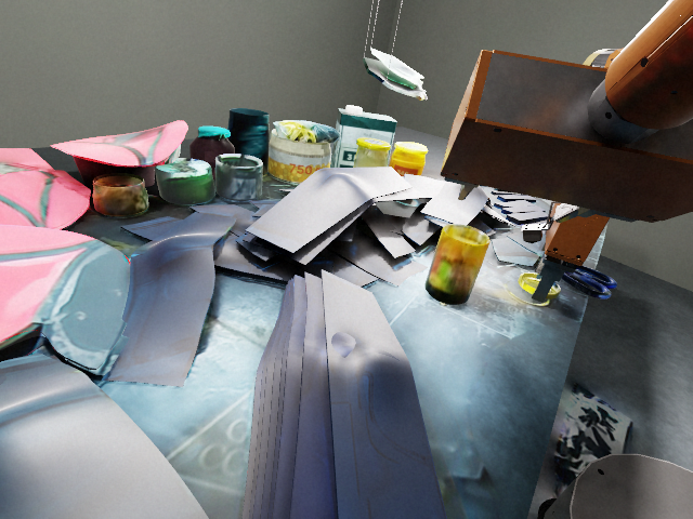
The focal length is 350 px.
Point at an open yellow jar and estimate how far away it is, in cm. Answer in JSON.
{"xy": [455, 243], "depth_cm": 41.8}
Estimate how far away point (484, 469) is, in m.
0.271
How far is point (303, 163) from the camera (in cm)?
75.1
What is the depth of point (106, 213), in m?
0.510
